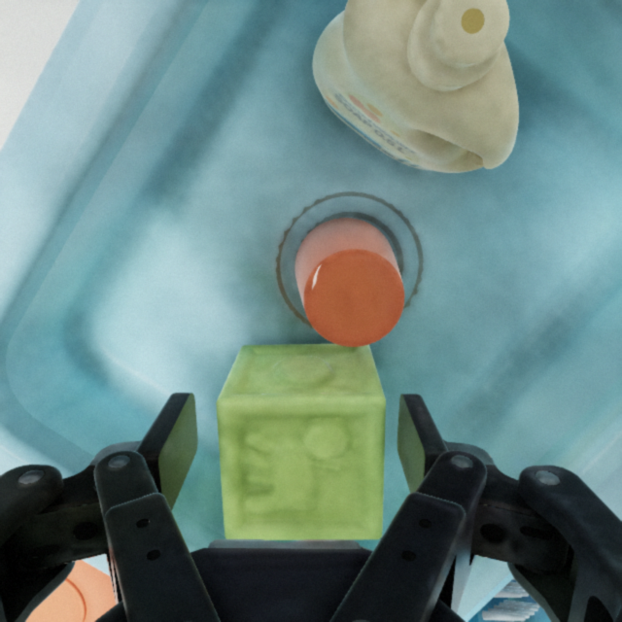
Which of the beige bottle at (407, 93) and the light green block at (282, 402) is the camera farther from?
The light green block lies farther out.

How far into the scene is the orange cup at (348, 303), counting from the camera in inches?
That's 5.8in.

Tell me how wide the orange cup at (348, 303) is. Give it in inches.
My estimate is 1.2in.

